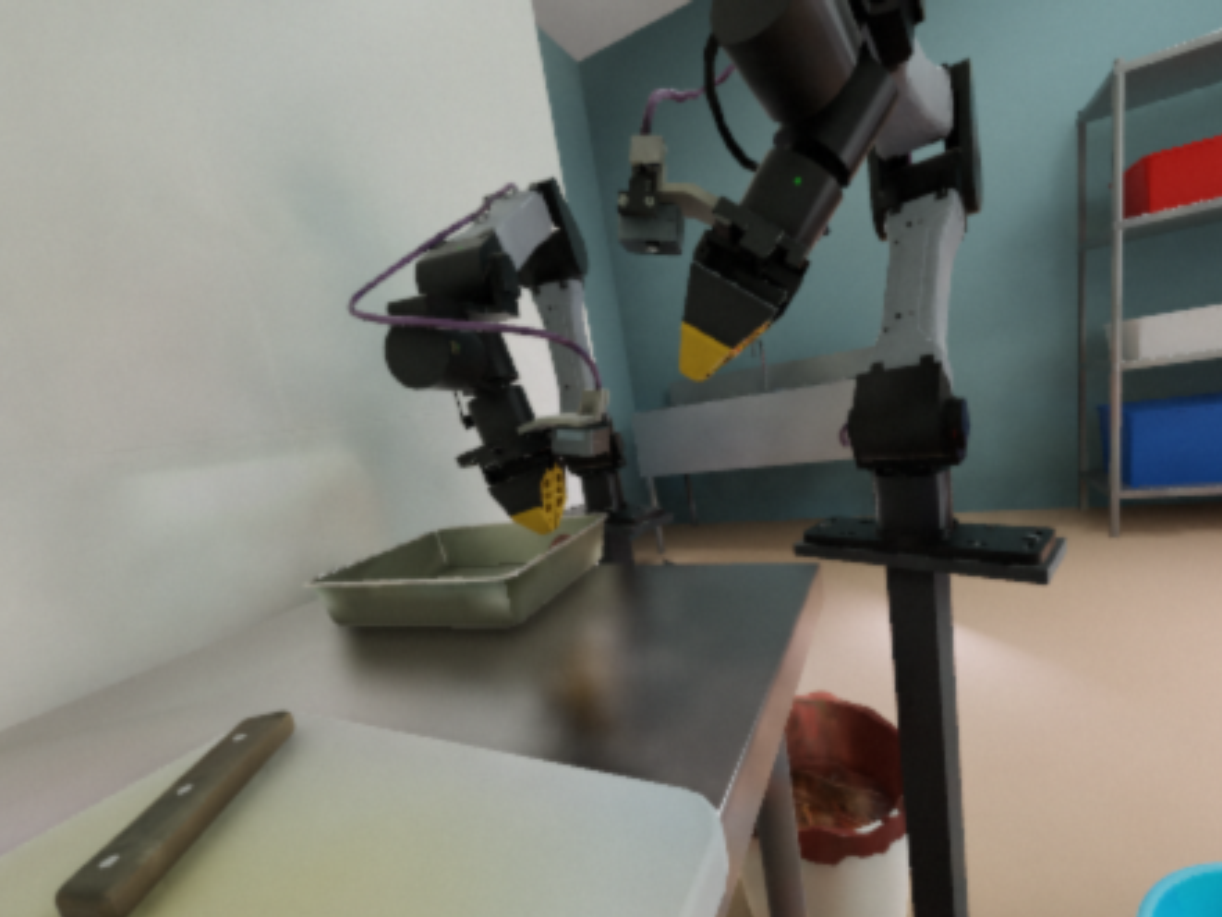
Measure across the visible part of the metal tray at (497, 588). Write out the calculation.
True size ≈ 26.8 cm
Opposite edges: (316, 590), (589, 566)
Size in pixels = √((589 - 316)² + (590 - 566)²) = 274 px
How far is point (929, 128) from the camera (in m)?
0.46
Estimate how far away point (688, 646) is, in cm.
37.1
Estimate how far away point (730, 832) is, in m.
0.23
